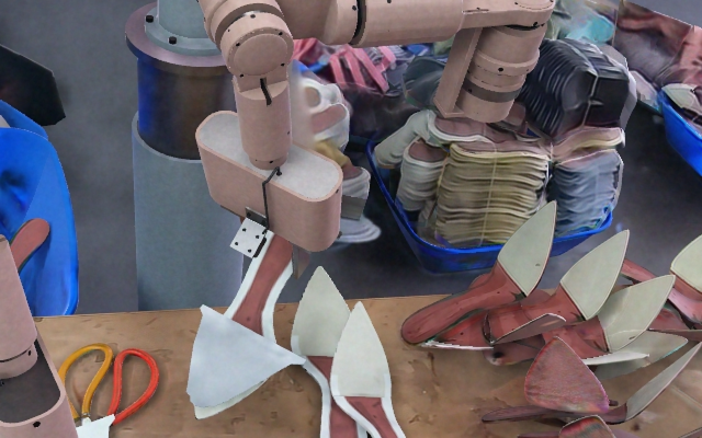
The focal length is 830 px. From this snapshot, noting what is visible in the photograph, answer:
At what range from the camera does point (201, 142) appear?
78.8cm

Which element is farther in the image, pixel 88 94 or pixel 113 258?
pixel 88 94

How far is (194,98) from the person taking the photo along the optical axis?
1.096 metres

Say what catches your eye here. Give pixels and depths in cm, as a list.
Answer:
- insole (361, 377): 98.5 cm
- scissors (144, 400): 94.8 cm

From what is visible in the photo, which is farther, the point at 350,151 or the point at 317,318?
the point at 350,151

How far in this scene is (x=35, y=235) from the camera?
1.326 metres

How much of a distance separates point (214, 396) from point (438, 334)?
31.9 centimetres

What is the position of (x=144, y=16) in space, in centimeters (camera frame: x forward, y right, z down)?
(112.4, -28.1, -27.5)

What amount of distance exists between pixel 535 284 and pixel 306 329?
29.9 centimetres

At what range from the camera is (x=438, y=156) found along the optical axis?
80.24 inches

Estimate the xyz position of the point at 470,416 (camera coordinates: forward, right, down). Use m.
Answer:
(1.006, 0.145, 0.241)

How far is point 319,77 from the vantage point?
2279mm

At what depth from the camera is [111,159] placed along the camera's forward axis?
7.853ft

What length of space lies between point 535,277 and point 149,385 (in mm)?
498

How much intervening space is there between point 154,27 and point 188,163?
189 millimetres

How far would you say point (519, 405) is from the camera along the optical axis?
102.9 centimetres

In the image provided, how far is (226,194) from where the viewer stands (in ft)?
2.735
